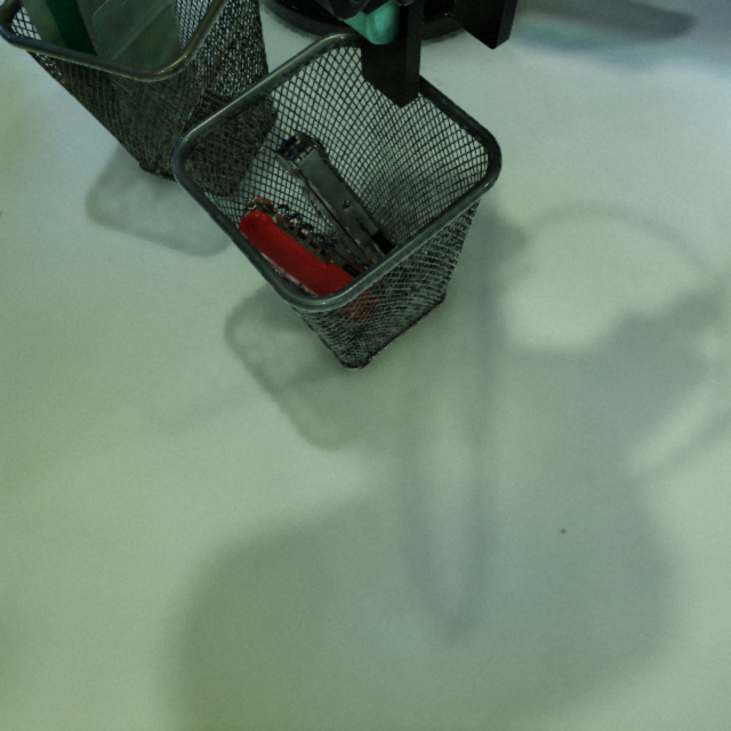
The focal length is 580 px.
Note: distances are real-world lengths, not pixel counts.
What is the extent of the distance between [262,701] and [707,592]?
19.8cm

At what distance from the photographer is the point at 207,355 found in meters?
0.31

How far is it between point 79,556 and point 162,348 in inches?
4.37

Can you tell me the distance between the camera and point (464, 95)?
0.35m

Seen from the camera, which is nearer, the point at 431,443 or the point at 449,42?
the point at 431,443

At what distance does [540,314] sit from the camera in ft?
0.99

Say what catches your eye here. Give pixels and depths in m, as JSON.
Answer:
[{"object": "mesh basket", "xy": [314, 318], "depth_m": 0.227}]

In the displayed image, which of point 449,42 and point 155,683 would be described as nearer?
point 155,683

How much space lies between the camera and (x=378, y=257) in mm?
264

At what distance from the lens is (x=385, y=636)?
25.6 centimetres

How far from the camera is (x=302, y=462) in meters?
0.29

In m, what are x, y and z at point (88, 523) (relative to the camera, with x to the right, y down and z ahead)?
(-0.137, 0.078, 0.286)

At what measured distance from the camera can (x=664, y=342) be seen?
290 mm

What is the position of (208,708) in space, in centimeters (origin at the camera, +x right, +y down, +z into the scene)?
(-6.9, 15.0, 25.3)

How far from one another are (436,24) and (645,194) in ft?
0.55

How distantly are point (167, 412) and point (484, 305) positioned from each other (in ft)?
0.58

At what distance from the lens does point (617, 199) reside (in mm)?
320

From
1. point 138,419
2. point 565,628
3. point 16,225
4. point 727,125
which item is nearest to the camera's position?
point 565,628
